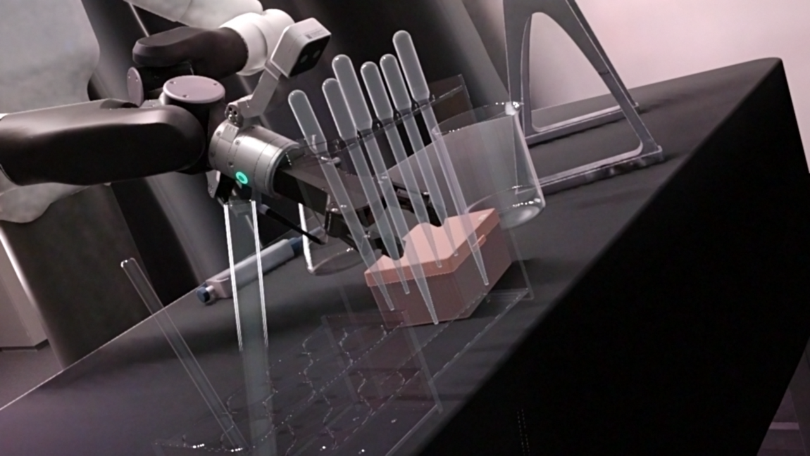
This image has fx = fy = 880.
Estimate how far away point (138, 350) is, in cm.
97.0
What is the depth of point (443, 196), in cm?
116.4
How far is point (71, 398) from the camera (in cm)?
88.9
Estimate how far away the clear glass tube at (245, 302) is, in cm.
49.9
